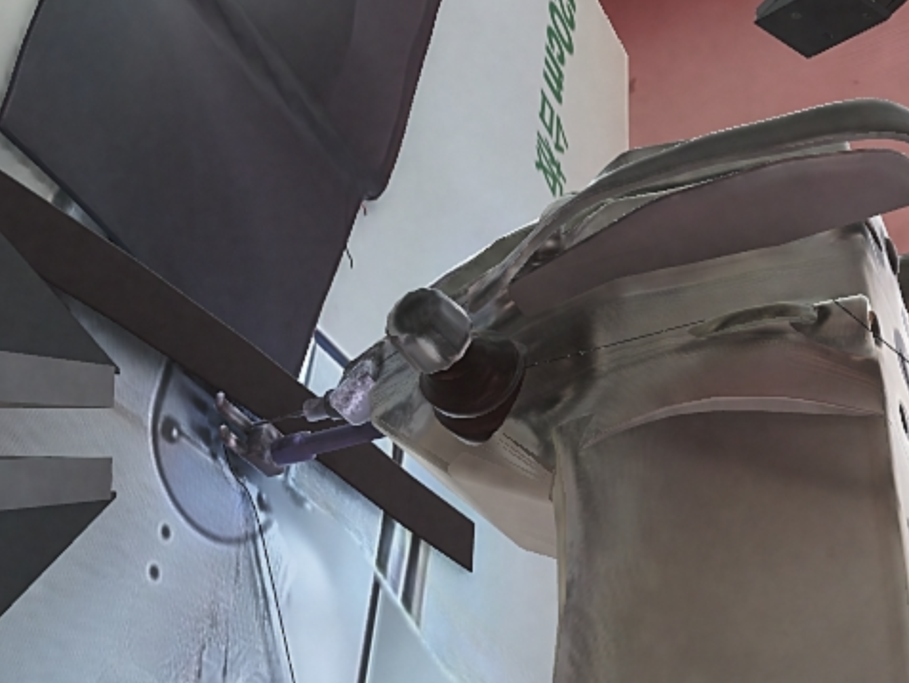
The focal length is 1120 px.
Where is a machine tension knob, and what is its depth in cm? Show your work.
Location: (427, 331)
Opposite edges: (404, 297), (455, 360)
Size in pixels = √((455 − 404)² + (360 − 297)²) = 81 px
Real size ≈ 1.9 cm
Distance from the camera = focal length × real size / size in pixels = 1120 × 1.9 / 81 = 26.3 cm
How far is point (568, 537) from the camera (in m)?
0.241
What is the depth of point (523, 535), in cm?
30.8
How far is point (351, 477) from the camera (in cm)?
42.6
